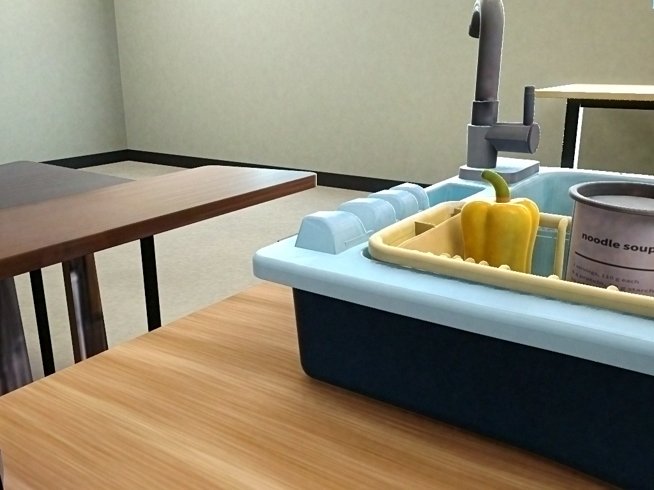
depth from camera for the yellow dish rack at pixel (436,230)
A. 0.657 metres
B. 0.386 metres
B
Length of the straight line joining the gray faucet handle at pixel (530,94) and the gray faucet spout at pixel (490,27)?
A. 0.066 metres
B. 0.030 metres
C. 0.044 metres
A
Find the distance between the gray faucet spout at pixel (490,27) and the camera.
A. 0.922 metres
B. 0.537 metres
B
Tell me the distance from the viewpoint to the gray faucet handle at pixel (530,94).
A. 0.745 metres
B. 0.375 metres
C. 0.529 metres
C
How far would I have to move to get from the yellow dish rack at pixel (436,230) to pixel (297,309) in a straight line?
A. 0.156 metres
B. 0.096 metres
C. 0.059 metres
B
